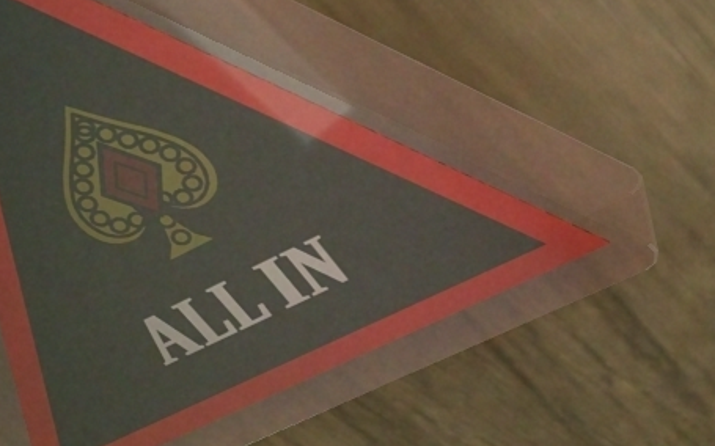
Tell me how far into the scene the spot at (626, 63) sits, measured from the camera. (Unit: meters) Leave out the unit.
0.115

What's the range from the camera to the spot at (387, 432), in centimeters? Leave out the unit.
14.2

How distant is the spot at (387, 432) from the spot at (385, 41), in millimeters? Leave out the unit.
45

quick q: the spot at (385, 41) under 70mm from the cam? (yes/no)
No

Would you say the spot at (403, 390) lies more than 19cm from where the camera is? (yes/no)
No

